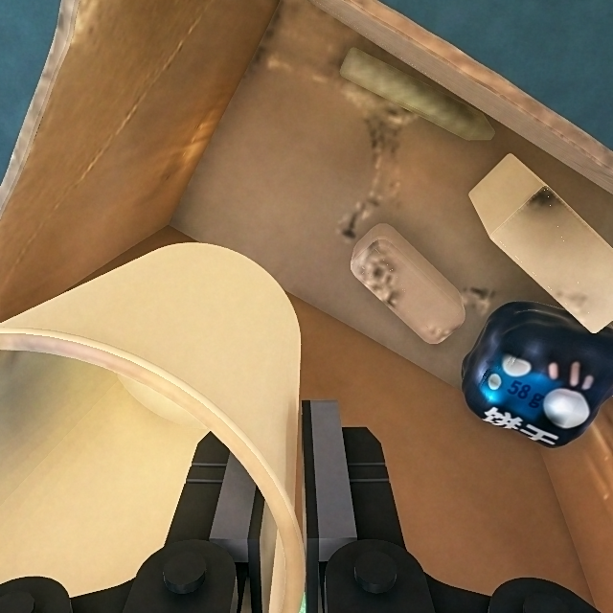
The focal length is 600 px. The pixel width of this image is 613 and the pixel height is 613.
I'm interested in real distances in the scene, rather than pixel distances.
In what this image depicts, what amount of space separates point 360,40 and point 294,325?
0.170m

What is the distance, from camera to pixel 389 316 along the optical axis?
31.1 cm

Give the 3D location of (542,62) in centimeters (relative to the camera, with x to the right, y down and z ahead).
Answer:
(10.2, -10.6, 26.1)

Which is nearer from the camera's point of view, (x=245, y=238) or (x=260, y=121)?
(x=260, y=121)

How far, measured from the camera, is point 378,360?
299mm

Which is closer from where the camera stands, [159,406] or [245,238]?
[159,406]

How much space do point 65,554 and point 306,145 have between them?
209 millimetres

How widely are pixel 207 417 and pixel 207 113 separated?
0.678 feet

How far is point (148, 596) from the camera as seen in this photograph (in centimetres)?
6.9

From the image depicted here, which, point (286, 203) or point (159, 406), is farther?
point (286, 203)

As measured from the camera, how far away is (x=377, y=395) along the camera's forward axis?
269 mm

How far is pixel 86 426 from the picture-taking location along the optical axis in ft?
0.482

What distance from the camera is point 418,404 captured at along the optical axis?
0.924ft

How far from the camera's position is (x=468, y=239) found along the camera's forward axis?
0.290 metres

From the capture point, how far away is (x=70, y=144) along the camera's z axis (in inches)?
6.35

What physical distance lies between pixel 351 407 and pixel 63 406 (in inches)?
5.22

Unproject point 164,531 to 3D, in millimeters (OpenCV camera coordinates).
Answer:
(-32, 51, 135)
